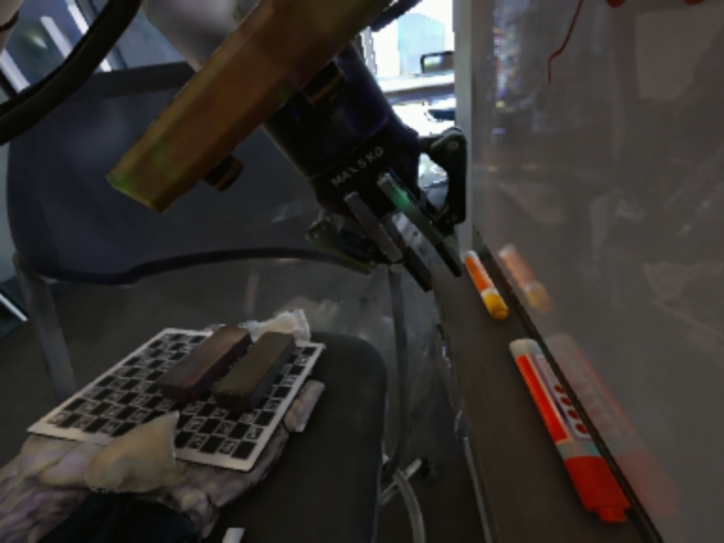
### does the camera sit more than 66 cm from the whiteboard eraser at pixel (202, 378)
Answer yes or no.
No.

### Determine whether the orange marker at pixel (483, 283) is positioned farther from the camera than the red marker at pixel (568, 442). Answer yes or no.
Yes.

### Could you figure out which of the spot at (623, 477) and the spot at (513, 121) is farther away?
The spot at (513, 121), I'd say.

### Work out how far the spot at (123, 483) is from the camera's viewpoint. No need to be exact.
About 35 cm.

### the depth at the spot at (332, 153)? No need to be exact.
The spot at (332, 153) sits about 18 cm away.

